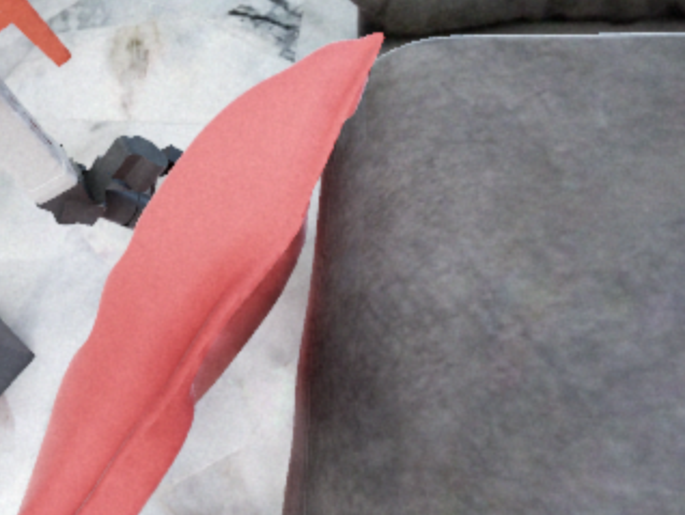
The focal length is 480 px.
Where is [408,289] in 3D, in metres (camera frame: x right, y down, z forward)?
(0.030, 0.018, 0.292)

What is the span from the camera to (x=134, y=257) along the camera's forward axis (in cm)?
25.3

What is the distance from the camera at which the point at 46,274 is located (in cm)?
76.1

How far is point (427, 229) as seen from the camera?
30.3 centimetres

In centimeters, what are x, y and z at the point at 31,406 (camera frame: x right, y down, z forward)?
(-50.7, 23.7, 67.8)

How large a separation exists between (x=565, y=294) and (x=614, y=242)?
0.122 ft

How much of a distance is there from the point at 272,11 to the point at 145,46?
28.1cm

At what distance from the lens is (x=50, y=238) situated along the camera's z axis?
2.586ft

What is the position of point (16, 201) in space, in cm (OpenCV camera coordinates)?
(-64.6, -11.1, 81.6)

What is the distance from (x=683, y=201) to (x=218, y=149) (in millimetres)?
242

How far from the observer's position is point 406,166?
32.6cm

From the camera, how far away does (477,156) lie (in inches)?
12.45

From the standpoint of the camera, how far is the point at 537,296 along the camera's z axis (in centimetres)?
27.5

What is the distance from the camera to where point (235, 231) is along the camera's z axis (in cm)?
24.2

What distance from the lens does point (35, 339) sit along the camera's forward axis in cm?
71.8

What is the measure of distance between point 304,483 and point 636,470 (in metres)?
0.170
